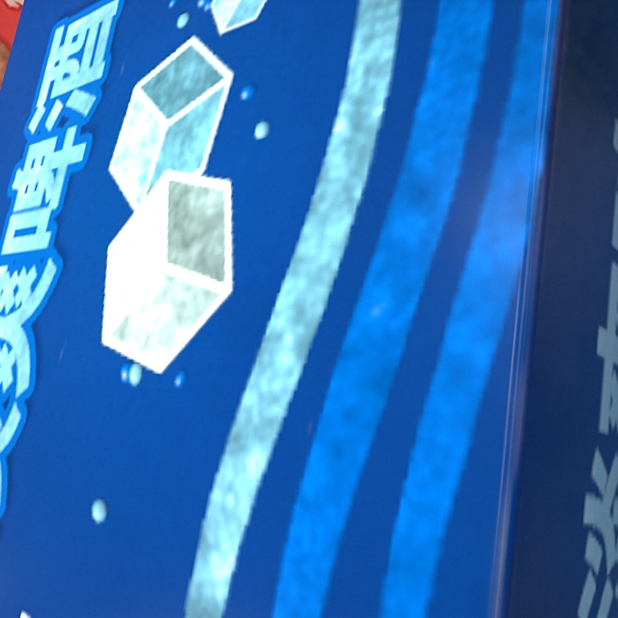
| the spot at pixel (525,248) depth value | 12.8 centimeters. |
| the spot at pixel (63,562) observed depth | 20.0 centimeters. |
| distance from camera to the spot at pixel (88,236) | 23.7 centimeters. |
